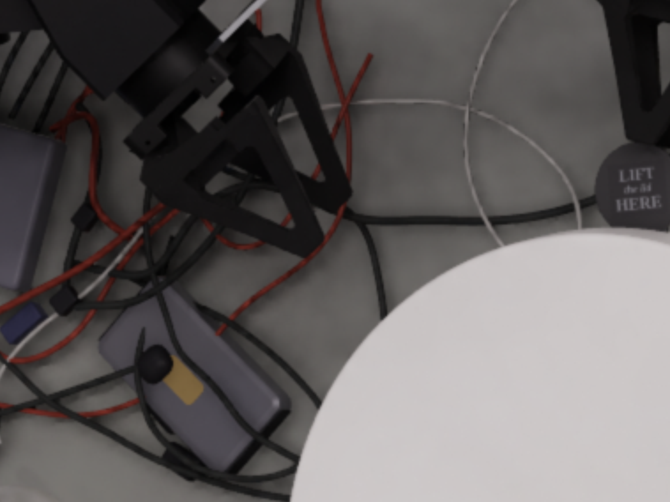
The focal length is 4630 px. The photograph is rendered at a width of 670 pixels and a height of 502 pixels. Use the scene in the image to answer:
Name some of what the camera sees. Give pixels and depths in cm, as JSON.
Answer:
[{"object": "dark grey box", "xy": [184, 409], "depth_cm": 274.6}]

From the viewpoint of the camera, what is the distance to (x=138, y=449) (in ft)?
9.03

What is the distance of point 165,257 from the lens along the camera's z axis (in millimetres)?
2754

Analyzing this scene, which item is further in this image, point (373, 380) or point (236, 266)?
point (236, 266)

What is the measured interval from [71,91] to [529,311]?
66.6 cm

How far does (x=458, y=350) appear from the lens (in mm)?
2218

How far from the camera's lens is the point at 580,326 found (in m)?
2.20

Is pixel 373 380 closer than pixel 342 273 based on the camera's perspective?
Yes

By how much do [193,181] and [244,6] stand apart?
1.877 feet

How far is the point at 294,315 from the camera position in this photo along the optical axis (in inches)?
108.02

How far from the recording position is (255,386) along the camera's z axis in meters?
2.73

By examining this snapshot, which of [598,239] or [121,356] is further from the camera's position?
[121,356]

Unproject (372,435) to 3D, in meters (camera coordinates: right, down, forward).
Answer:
(0.018, 0.089, 2.231)

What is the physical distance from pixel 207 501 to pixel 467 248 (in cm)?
22.2

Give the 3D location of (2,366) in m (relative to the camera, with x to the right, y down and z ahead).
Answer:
(-0.200, 0.070, 2.791)

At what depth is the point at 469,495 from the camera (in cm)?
221.2

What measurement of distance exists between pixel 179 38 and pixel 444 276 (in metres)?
0.17

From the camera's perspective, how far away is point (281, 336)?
2746 millimetres
